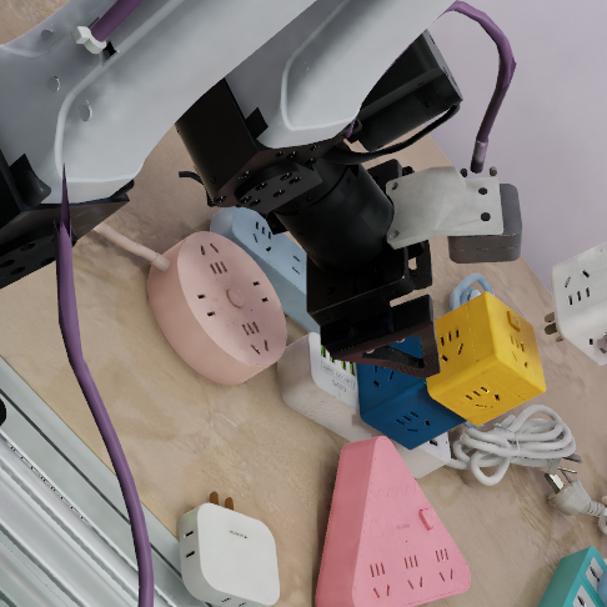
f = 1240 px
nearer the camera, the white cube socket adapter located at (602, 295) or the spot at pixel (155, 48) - The spot at pixel (155, 48).
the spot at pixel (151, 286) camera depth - 80cm.
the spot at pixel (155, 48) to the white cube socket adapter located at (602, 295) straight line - 40cm.
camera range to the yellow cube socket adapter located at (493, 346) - 81cm.
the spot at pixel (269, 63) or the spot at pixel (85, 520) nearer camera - The spot at pixel (269, 63).
